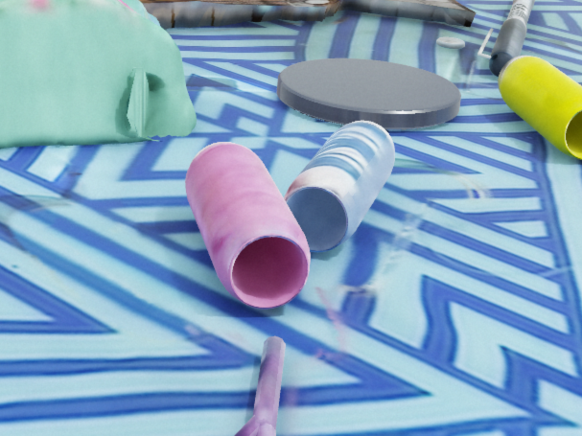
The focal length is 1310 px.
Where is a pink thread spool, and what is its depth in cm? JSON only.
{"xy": [251, 250], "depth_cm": 32.1}
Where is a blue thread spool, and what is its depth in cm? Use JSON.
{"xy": [317, 199], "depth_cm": 35.3}
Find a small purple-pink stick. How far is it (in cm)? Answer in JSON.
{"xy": [272, 363], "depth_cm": 26.4}
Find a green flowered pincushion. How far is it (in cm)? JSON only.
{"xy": [66, 48], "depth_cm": 39.9}
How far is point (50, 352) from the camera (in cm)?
27.1
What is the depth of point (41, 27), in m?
0.398
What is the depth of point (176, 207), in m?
0.352
